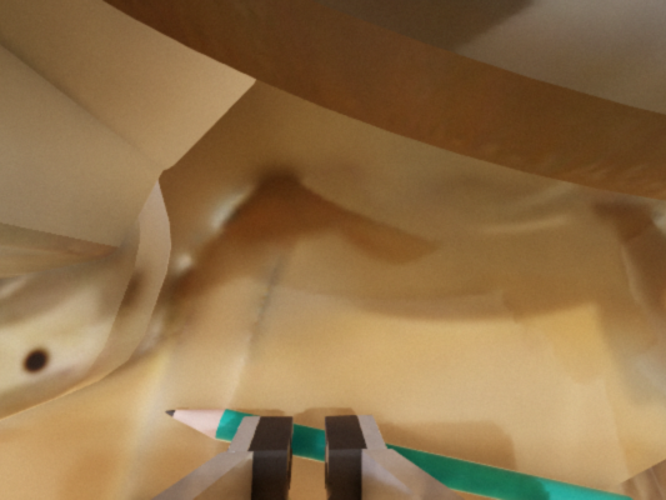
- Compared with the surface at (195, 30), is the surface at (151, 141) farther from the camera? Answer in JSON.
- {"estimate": true}
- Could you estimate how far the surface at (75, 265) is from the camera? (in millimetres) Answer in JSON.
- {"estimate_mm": 67}
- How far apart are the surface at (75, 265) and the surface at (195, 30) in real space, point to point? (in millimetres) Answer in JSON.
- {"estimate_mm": 76}
